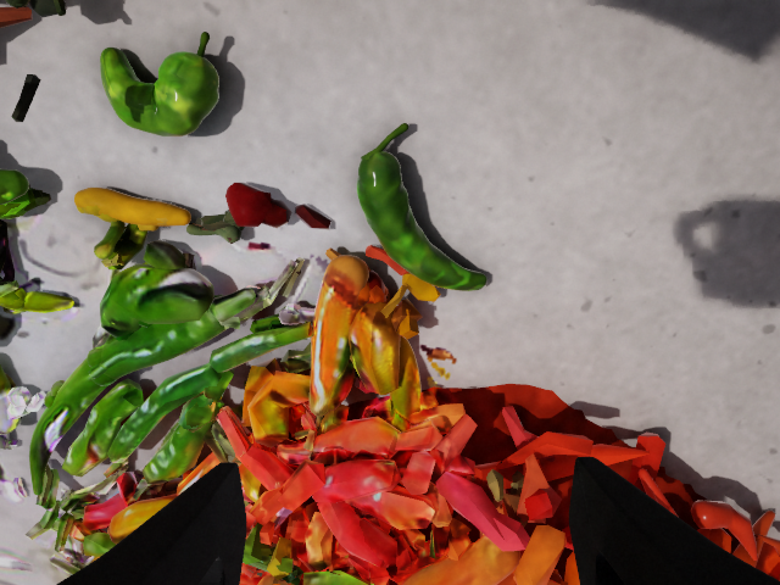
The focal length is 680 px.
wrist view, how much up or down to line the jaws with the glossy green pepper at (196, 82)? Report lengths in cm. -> 2.1 cm up
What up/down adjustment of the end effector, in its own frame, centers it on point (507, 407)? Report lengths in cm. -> 19.4 cm down
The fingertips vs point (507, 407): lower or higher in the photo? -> Lower
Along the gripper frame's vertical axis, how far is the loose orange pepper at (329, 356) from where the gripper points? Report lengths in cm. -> 14.4 cm down
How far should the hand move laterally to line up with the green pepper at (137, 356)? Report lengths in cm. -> 16.1 cm left
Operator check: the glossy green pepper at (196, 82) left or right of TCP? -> Left
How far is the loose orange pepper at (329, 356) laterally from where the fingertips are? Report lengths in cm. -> 4.2 cm left
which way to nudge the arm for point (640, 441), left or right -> Right
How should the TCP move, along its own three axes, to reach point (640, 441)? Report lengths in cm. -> 16.9 cm right, 22.1 cm down, 29.0 cm forward
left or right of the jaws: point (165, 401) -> Left
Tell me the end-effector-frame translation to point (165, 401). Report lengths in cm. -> 15.2 cm left, 18.3 cm down, 28.1 cm forward
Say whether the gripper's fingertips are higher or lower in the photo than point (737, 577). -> Higher
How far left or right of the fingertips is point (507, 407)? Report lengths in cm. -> 7.5 cm right
